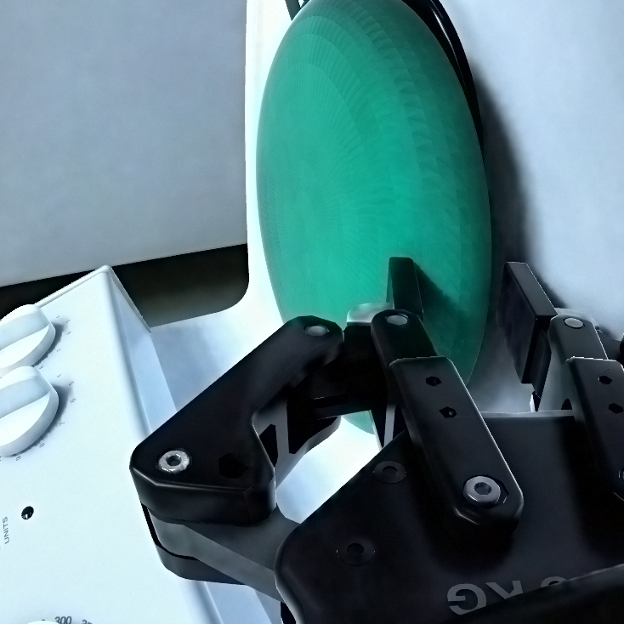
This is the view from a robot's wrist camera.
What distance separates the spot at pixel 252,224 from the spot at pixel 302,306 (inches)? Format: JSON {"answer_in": 6.4}
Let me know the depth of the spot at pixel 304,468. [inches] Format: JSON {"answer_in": 11.6}
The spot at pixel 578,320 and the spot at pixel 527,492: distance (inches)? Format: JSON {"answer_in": 2.2}
